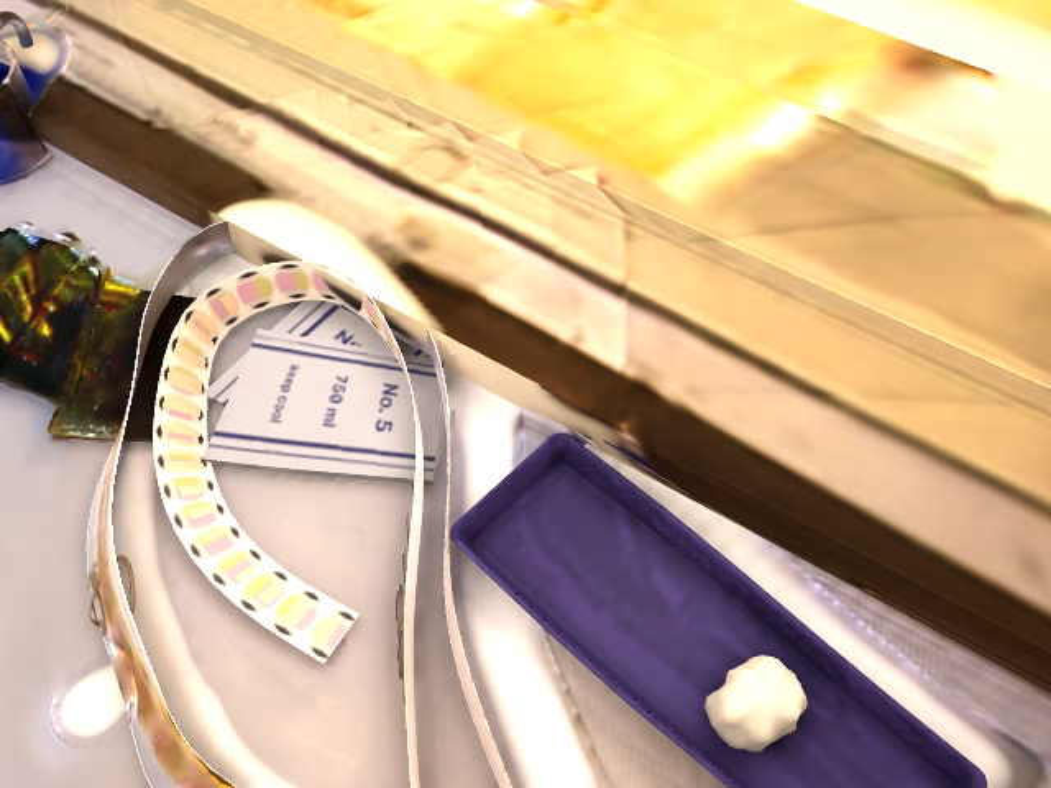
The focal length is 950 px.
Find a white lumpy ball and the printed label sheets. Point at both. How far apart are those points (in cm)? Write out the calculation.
White lumpy ball: at (752, 706), depth ≈ 36.0 cm
Printed label sheets: at (339, 416), depth ≈ 45.5 cm
Difference in the image plane ≈ 20.6 cm
Depth difference = 45.5 - 36.0 = 9.5 cm
Distance = √(difference in the image plane² + depth difference²) = √(20.6² + 9.5²) = 22.7 cm
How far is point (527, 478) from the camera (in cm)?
43.3
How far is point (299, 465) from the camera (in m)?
0.44
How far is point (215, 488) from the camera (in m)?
0.44
